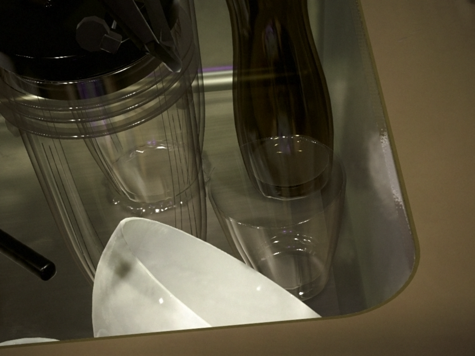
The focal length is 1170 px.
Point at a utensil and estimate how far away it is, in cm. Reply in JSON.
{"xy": [39, 263], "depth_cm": 44.2}
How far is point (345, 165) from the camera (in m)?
0.71
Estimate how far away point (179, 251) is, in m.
0.62
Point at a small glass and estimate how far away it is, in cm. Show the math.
Position in the image: (292, 225)
Edge pixels: (210, 201), (340, 226)
Span in the image = √((340 − 210)² + (226 − 201)²) = 132 px
True span ≈ 7.2 cm
Depth = focal length × true span ÷ span in the image = 1170 × 7.2 ÷ 132 = 63.8 cm
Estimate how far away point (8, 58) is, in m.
0.54
